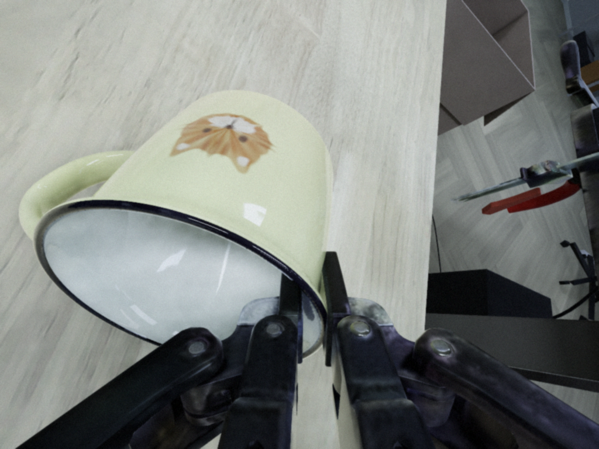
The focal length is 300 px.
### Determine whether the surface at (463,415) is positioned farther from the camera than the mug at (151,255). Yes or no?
no

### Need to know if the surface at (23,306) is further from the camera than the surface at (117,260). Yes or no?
yes

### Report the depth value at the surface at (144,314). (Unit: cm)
13.0 cm

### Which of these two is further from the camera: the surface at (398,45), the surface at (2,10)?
the surface at (398,45)

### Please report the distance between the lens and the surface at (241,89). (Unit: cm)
23.3 cm

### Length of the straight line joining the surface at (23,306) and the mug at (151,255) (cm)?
6.7 cm

